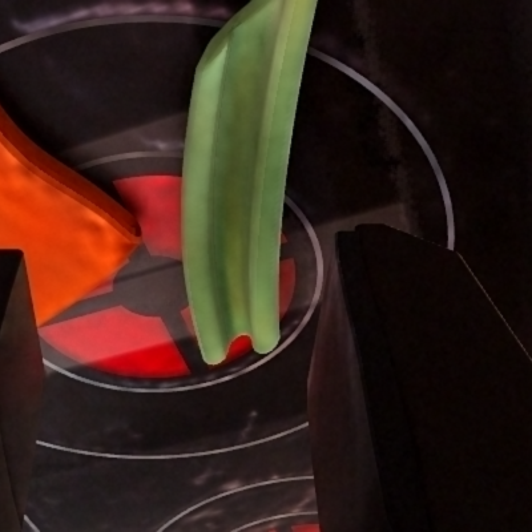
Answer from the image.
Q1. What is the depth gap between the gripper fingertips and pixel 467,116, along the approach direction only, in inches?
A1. 2.1

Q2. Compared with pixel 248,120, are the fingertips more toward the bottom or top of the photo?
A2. bottom

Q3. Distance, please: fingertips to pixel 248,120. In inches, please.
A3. 2.0

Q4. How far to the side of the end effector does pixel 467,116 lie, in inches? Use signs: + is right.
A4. 1.8

